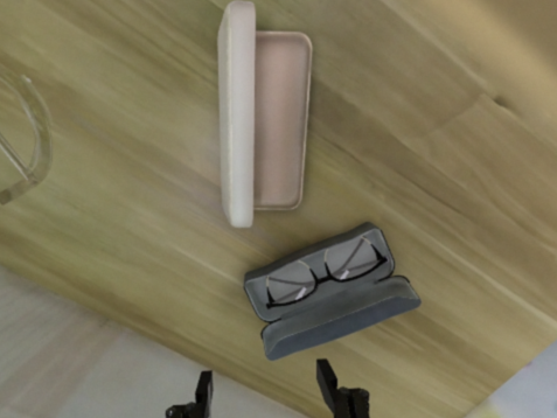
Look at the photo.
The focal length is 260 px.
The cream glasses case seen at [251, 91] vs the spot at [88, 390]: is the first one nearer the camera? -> yes
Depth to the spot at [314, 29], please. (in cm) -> 24.9 cm
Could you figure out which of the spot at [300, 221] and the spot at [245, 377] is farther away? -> the spot at [245, 377]
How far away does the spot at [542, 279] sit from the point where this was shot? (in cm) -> 34.6 cm
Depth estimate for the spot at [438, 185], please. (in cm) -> 30.1 cm
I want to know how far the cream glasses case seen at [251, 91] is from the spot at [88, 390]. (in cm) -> 32.2 cm
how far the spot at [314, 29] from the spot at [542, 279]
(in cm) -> 39.2 cm
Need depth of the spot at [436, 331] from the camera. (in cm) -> 35.7 cm
